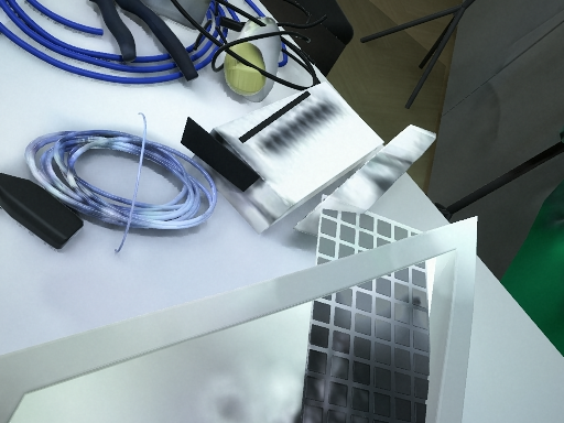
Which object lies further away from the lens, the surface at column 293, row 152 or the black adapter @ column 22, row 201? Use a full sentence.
Of the surface at column 293, row 152 and the black adapter @ column 22, row 201, the camera is farther from the surface at column 293, row 152.
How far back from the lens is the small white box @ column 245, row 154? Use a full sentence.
The small white box @ column 245, row 154 is at a depth of 15.5 inches.
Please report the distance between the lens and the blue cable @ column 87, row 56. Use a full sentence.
Along the camera's viewing axis, the blue cable @ column 87, row 56 is 16.3 inches out.
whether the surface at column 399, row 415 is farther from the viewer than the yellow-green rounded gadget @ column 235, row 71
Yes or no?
no
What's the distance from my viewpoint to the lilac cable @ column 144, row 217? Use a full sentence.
From the viewpoint of this photo, the lilac cable @ column 144, row 217 is 14.2 inches away.
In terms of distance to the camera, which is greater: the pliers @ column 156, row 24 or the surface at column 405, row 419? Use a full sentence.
Between the pliers @ column 156, row 24 and the surface at column 405, row 419, the more distant from the lens is the pliers @ column 156, row 24.
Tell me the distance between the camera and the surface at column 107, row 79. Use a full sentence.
Along the camera's viewing axis, the surface at column 107, row 79 is 16.4 inches out.
